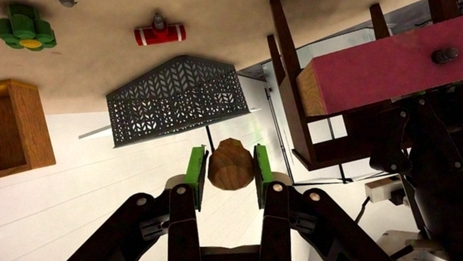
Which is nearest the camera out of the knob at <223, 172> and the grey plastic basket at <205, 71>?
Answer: The knob is closest.
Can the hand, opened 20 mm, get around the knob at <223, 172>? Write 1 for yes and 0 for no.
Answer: 0
